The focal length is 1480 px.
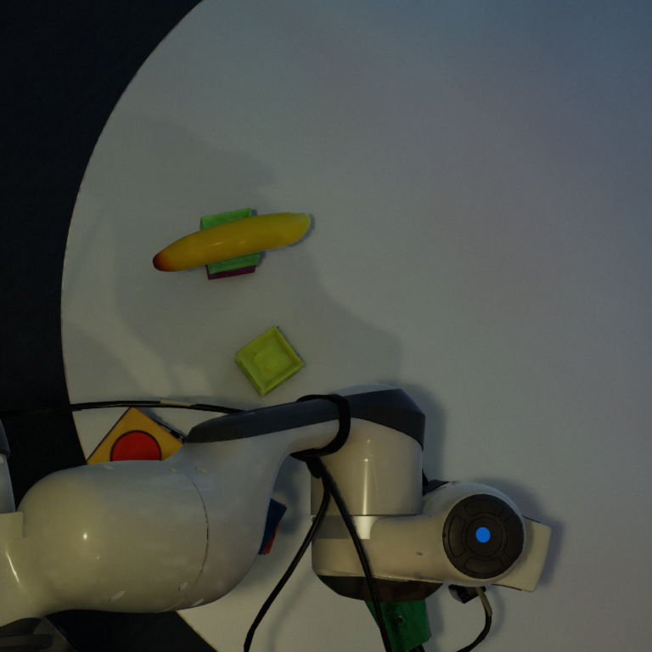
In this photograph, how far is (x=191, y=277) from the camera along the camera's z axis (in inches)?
65.88

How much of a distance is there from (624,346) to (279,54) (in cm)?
52.6

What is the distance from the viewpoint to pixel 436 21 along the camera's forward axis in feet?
5.743

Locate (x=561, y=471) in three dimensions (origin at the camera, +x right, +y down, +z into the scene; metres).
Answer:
(0.268, 0.166, 1.682)

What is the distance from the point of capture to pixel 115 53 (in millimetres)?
2464

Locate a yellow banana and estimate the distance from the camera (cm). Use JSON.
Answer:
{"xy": [220, 248], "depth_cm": 153.7}

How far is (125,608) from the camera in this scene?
3.344 ft

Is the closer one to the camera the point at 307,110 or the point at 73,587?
the point at 73,587

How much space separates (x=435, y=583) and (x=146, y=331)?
555 mm

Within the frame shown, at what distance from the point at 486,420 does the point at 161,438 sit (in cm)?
40.2

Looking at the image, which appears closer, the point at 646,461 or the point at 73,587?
the point at 73,587

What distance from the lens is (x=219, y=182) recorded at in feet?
5.557

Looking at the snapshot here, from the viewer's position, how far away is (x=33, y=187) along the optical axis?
241.6cm

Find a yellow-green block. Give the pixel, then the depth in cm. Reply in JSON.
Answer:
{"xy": [264, 352], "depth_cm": 161.7}

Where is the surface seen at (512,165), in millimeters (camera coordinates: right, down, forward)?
(219, -189, 1732)

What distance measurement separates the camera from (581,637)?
5.428 feet

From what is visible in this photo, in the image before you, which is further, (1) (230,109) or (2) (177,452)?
(1) (230,109)

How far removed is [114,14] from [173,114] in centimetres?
84.2

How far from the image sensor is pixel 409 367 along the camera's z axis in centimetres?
168.3
